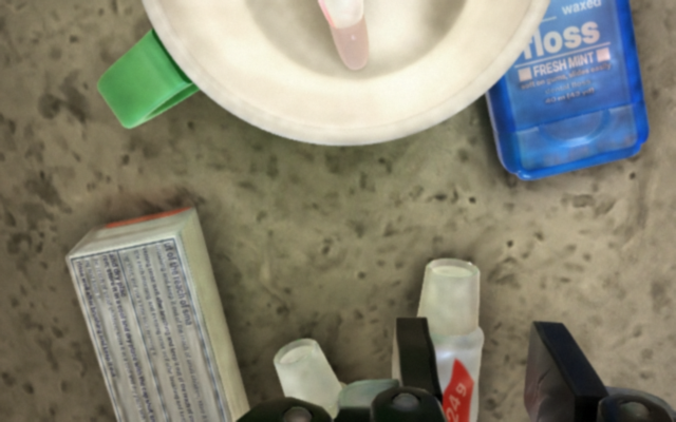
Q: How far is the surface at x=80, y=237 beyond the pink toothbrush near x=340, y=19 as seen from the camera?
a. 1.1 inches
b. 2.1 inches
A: b.
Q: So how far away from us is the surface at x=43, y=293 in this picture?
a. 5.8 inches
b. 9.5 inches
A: b.
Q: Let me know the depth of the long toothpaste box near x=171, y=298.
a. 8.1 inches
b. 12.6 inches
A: a.
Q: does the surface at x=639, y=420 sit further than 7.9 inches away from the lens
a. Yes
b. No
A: b.
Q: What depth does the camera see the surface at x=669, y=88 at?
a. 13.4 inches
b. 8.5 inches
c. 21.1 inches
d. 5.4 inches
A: b.
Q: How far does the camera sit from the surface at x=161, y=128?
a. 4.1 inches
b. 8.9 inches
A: b.
